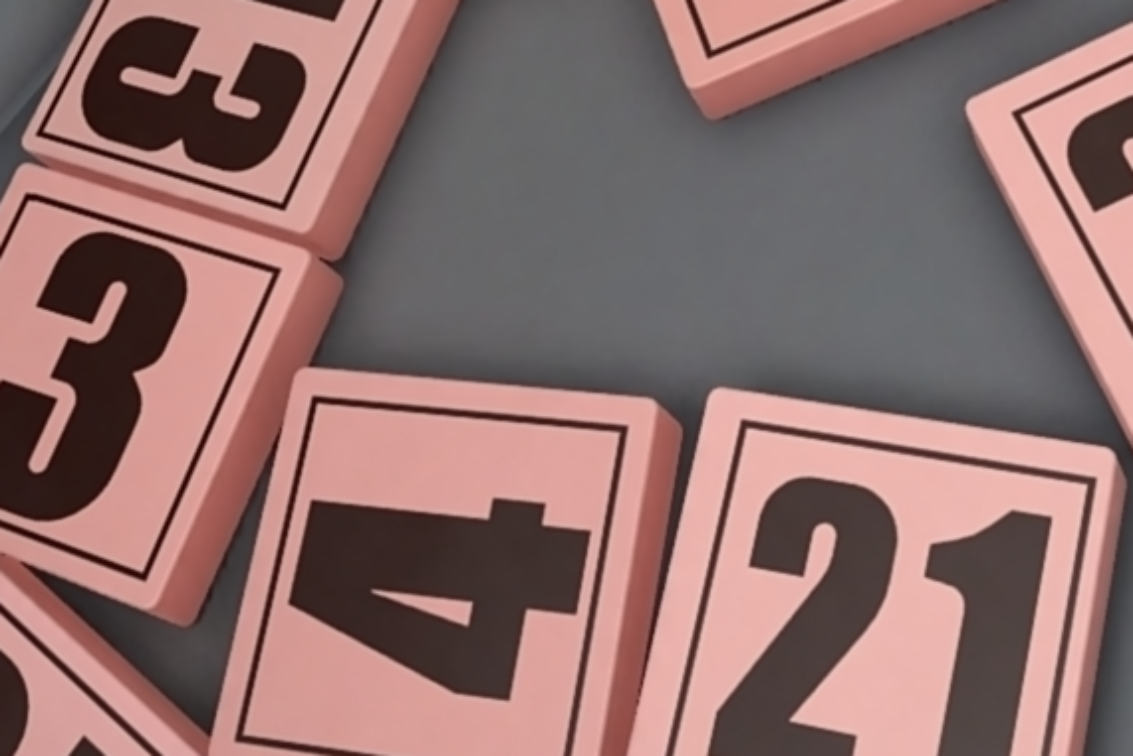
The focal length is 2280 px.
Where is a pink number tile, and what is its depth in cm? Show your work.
Pixel: (54, 407)
Edge pixels: (23, 562), (180, 210)
Span in pixels = sqrt((180 - 23)**2 + (562 - 210)**2) = 385 px
True span ~ 3.0 cm
Depth = focal length * true span / span in pixels = 2280 * 3.0 / 385 = 17.8 cm
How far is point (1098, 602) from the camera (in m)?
0.15
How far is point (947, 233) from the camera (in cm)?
17.4
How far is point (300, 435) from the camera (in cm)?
17.4
